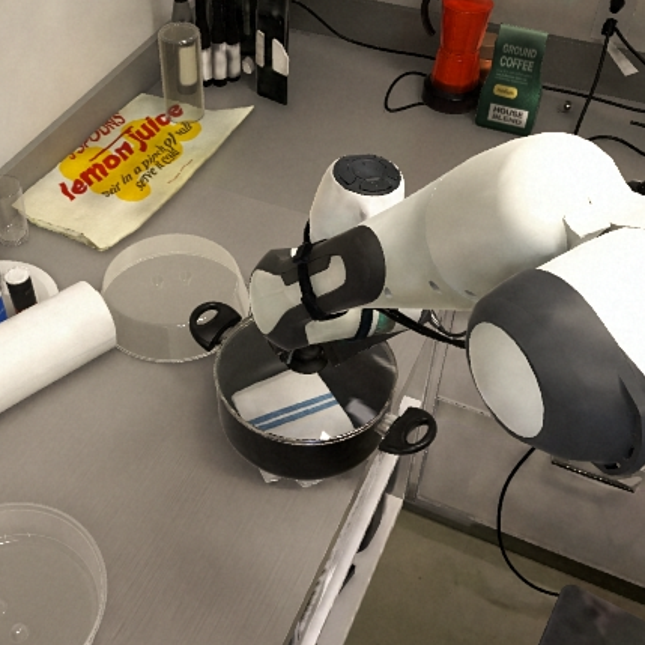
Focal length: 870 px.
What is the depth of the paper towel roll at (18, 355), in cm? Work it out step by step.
Physical size ≈ 11.4 cm
Edge pixels: (0, 323), (38, 389)
Apparent size = √((38 − 0)² + (389 − 323)²) = 76 px
Distance from the camera = focal length × physical size / apparent size = 870 × 11.4 / 76 = 130.5 cm
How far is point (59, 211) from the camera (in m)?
1.604
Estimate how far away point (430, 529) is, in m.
2.155
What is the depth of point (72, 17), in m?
1.631
